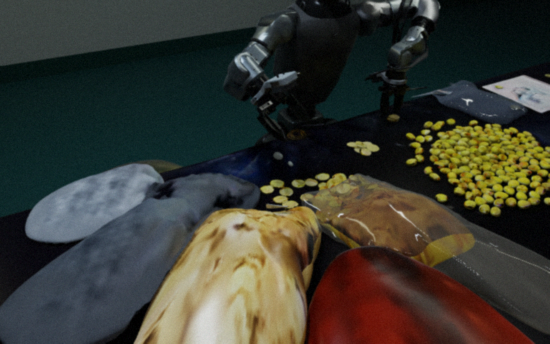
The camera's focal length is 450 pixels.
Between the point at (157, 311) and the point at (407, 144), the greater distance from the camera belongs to the point at (407, 144).
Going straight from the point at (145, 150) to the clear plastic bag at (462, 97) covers 1.87 metres.
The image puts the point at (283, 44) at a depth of 1.25 metres.
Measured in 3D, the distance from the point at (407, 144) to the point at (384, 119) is 0.16 metres.
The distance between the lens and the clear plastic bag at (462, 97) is 1.43 metres.
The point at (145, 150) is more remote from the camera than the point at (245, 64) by 1.75 metres.
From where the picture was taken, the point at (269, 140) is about 1.40 metres away.
